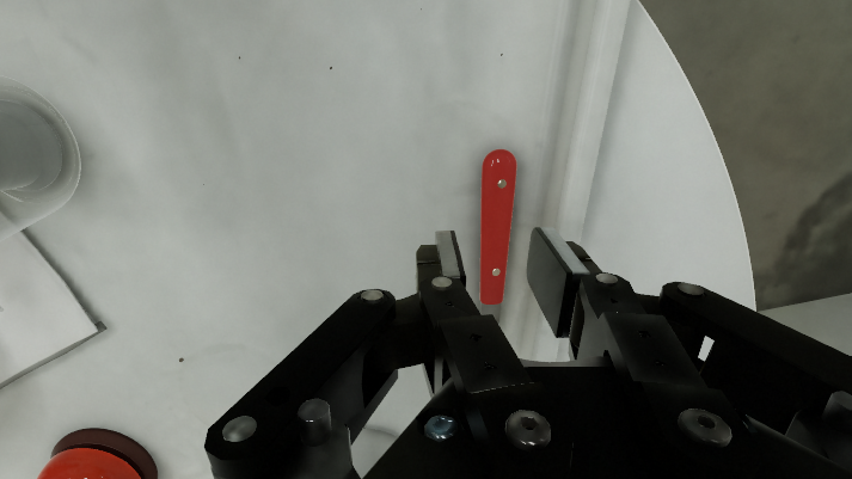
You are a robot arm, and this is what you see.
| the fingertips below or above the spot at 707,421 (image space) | above |
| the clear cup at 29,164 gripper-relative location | 187 millimeters to the left, then 21 millimeters up, then 42 millimeters forward |
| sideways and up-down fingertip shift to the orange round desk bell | 219 millimeters to the left, then 172 millimeters down |
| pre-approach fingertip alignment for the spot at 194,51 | 131 millimeters to the left, then 61 millimeters up |
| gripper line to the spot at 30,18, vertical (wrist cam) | 75 millimeters up |
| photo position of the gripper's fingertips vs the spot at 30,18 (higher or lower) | lower |
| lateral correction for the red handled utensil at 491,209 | 16 millimeters to the right |
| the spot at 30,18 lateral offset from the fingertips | 204 millimeters to the left |
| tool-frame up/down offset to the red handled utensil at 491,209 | 13 millimeters down |
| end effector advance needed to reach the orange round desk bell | 44 millimeters |
